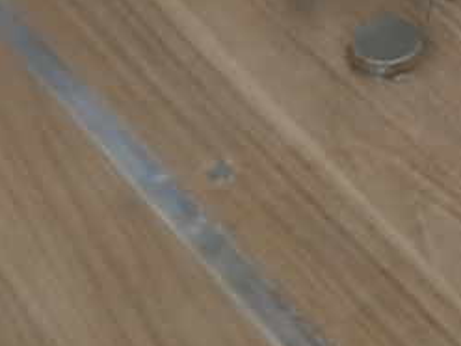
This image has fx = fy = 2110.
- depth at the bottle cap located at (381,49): 45.2 in
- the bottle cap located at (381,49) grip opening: 1.5 in
